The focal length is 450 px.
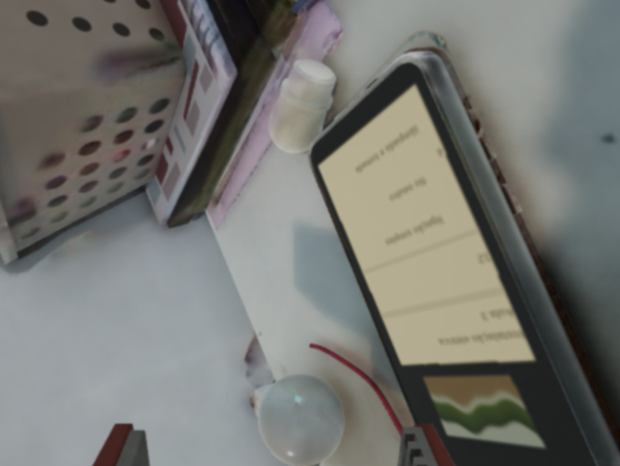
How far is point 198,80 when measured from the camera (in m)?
0.245

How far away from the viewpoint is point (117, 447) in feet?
0.280

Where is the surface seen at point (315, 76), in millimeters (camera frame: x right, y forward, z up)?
(2, 211, 73)

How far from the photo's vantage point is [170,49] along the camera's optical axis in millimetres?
247

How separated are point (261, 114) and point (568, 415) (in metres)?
0.218

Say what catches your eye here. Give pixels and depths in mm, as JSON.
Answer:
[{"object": "dark phone", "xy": [448, 211], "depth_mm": 167}, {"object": "small bottle", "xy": [310, 104], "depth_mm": 216}, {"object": "white light bulb", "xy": [291, 419], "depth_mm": 263}, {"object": "dark book", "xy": [254, 50], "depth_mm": 219}, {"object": "perforated basket", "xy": [92, 115], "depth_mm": 229}]

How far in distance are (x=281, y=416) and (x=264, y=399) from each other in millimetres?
21

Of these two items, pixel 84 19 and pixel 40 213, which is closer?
pixel 84 19

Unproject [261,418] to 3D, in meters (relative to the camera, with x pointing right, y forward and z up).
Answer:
(-0.031, 0.277, -0.118)

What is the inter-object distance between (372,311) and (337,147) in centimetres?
7.9

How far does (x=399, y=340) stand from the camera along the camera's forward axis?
20.6 cm

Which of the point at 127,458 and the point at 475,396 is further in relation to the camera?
the point at 475,396

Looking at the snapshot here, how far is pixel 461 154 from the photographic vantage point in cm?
15.7

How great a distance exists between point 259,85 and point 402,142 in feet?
0.314

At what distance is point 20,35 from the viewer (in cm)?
19.2

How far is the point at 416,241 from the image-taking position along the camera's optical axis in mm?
182

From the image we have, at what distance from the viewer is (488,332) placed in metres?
0.166
